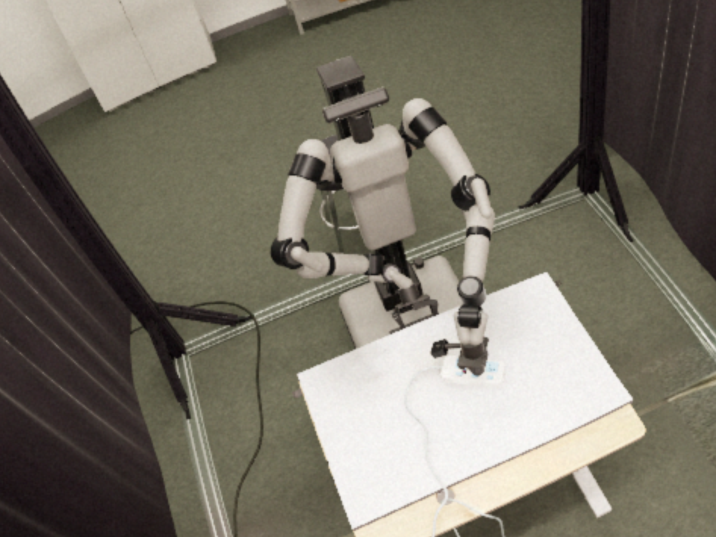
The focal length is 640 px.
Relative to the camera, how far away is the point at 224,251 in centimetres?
321.2

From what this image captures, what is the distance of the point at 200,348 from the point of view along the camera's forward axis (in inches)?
110.97

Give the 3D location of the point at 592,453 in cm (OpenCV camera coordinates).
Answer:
(58.7, 46.0, 149.2)

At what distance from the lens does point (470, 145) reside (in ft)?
10.875

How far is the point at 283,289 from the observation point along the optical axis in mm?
2948

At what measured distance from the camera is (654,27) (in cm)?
235.3

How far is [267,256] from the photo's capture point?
3.115 metres

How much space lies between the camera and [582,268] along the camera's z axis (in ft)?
8.658

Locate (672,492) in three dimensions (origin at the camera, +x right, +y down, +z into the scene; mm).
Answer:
(1077, 759, 1927)

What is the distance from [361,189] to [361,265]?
0.216 meters

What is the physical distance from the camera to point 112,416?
231.0 cm

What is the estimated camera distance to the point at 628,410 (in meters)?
1.540

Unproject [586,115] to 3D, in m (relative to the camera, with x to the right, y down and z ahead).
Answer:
(0.946, -0.672, 2.570)
